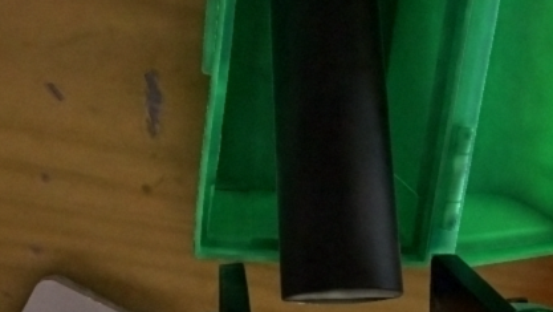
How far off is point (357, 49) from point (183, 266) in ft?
0.394

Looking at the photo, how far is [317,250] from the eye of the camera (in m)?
0.171

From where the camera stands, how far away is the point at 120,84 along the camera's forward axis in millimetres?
226

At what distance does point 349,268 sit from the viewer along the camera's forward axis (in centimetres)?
17.0

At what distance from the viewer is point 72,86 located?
0.224 meters

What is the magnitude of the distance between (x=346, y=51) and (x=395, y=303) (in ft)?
0.417

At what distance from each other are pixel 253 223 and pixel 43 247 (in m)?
0.098

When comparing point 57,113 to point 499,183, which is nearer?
point 57,113

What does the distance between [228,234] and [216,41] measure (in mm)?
64

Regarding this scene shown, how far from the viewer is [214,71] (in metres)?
0.169

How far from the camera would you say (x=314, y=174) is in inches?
6.90

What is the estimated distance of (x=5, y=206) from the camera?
0.760 feet

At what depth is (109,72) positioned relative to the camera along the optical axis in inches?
8.85

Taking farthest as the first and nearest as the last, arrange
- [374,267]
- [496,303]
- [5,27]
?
1. [5,27]
2. [374,267]
3. [496,303]

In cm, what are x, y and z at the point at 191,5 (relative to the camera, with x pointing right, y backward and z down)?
(-3.3, -22.3, -5.9)

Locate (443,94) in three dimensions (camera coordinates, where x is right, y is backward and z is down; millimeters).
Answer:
(53, -185, -19)

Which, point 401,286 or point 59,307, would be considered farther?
point 59,307
